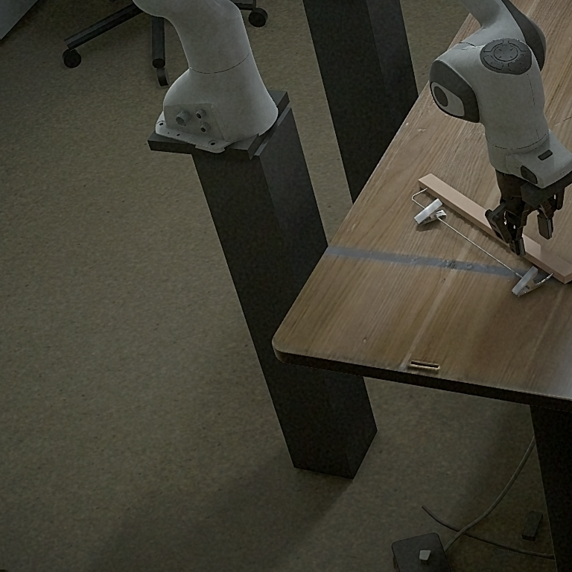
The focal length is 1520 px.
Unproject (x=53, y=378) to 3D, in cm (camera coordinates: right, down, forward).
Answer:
(-55.6, 22.2, 363.6)

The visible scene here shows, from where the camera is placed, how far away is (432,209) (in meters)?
2.376

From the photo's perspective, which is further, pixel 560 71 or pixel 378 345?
pixel 560 71

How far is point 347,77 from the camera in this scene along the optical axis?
3.103 meters

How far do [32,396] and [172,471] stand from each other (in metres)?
0.475

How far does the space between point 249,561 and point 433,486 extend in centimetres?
40.9

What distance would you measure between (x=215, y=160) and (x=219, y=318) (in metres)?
1.028

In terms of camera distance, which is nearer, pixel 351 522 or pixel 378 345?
pixel 378 345

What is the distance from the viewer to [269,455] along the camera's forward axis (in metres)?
3.297

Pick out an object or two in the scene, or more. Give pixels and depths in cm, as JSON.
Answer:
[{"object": "wooden trouser hanger", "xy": [468, 211], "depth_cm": 236.7}]

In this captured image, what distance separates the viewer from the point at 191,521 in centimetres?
320.5

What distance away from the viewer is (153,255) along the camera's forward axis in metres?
3.902

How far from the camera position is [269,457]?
329.1cm

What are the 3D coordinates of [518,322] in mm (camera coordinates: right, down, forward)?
(335, 52, 2183)

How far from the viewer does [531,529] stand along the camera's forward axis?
9.769 feet

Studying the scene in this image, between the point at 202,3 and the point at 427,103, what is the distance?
17.48 inches

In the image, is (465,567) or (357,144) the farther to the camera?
(357,144)

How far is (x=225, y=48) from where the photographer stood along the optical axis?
8.310 feet
